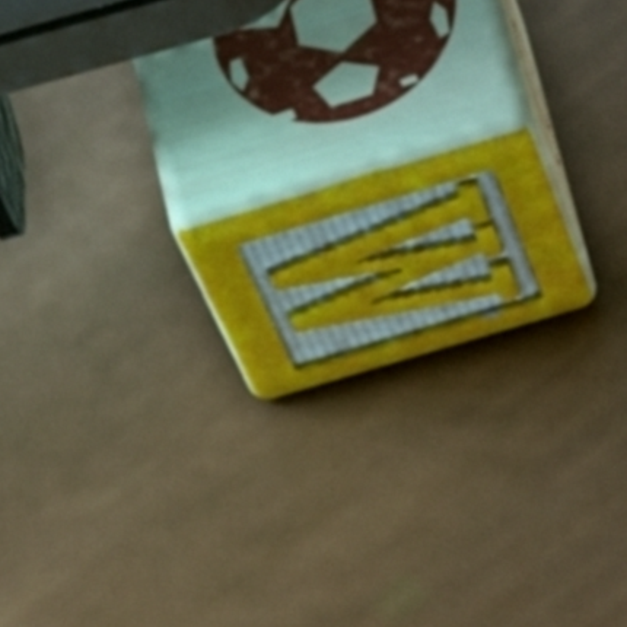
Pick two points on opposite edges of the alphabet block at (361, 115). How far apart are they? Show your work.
Real size ≈ 3.2 cm
Edges: (159, 175), (535, 65)
Apparent size = √((535 − 159)² + (175 − 65)²) = 392 px
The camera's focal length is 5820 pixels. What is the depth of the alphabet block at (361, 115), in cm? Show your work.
Depth = focal length × real size ÷ apparent size = 5820 × 3.2 ÷ 392 = 47.5 cm
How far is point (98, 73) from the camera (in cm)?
50.9
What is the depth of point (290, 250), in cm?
46.9
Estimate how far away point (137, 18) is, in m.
0.364
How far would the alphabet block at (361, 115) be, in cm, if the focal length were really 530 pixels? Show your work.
Depth = focal length × real size ÷ apparent size = 530 × 3.2 ÷ 392 = 4.3 cm
